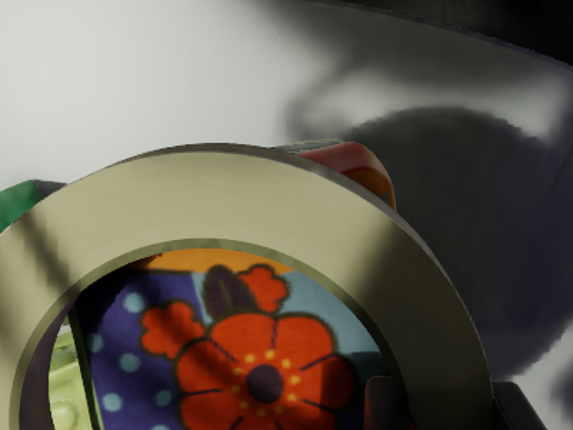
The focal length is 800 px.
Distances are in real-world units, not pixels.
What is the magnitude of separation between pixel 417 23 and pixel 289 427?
19.0cm

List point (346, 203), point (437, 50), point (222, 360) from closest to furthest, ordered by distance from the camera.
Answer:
point (346, 203)
point (222, 360)
point (437, 50)

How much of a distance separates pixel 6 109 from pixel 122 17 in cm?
6.1

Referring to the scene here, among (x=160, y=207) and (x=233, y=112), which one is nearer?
(x=160, y=207)

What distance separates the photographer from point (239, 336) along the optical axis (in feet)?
0.572

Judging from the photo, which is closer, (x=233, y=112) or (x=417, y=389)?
(x=417, y=389)

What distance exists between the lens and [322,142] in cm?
31.1

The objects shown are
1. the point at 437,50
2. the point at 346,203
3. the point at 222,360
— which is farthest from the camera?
the point at 437,50

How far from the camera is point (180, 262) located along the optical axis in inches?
6.69

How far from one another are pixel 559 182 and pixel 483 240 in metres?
0.038

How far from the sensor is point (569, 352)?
0.339 metres

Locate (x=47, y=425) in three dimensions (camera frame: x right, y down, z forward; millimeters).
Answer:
(-53, 46, 174)

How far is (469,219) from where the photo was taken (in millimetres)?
330

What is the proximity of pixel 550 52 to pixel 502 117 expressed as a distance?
2.510 feet

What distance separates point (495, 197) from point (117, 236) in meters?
0.213

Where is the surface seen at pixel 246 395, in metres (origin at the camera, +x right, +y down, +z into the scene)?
(-0.009, 0.041, 0.178)

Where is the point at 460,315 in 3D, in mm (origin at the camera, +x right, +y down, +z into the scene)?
(33, 19, 151)

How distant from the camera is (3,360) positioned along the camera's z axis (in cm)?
15.6

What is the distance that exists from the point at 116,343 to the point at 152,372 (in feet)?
0.034

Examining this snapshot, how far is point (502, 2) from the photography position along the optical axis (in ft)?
3.329

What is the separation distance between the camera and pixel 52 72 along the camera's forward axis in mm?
324

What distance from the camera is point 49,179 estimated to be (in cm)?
33.2

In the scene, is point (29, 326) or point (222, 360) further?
point (222, 360)
